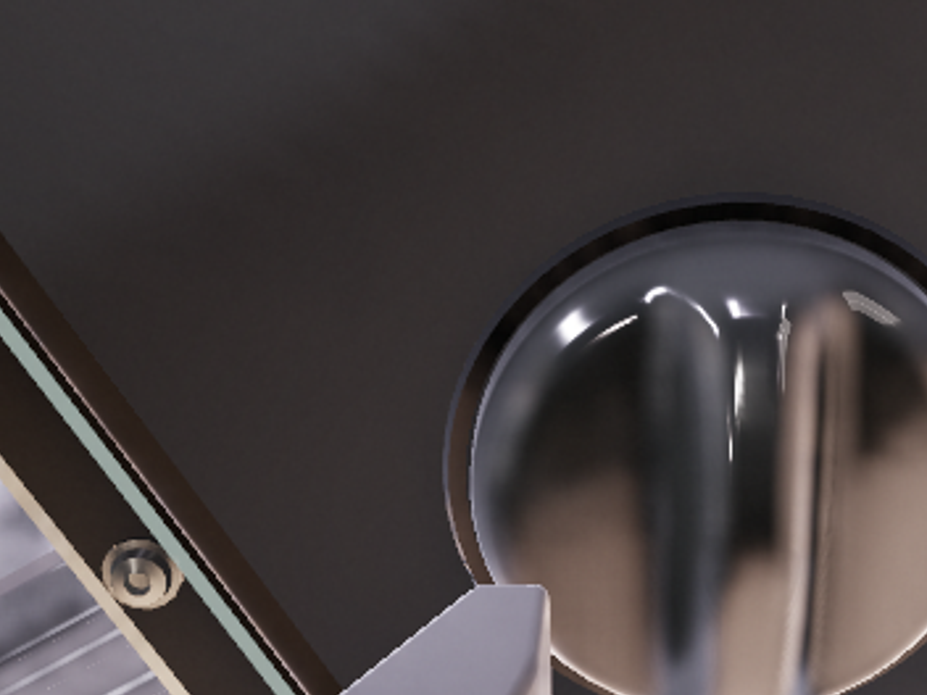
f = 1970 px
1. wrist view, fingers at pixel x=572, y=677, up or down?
down
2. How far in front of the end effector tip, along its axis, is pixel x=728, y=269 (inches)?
0.8
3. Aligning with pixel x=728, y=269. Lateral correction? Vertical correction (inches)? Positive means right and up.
(-0.1, 0.7)
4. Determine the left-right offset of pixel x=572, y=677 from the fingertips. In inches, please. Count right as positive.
-0.5
